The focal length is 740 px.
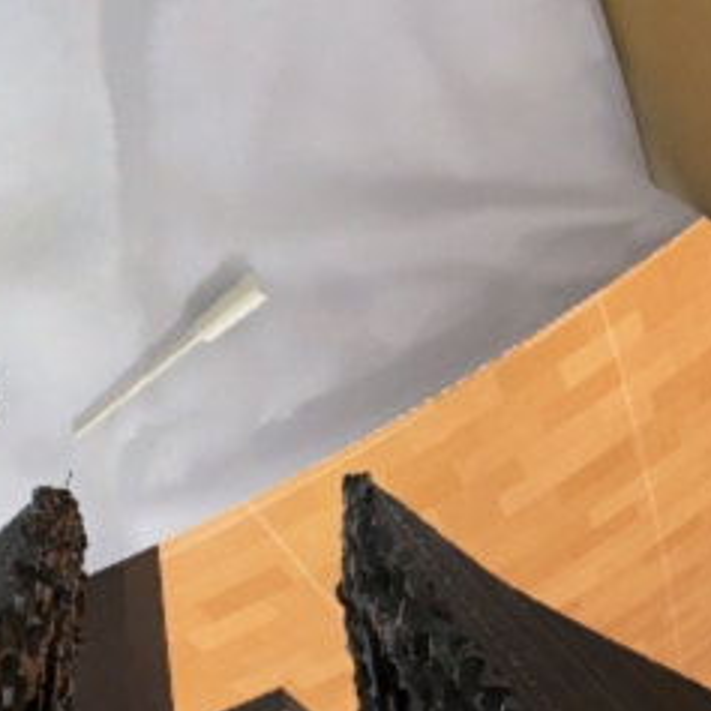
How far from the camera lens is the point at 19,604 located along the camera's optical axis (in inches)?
2.59

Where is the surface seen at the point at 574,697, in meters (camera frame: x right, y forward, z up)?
(0.017, 0.051, -0.025)

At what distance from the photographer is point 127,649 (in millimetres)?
348

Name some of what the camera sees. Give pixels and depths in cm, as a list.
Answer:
- cream-white rod (217, 322): 18.4 cm

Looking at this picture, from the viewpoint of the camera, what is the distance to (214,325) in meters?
0.184

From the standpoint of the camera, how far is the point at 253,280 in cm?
18.5

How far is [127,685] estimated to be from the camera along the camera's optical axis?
1.078ft

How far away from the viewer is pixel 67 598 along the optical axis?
3.50 inches

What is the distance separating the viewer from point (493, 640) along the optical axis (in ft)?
0.195

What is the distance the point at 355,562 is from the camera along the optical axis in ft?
0.309
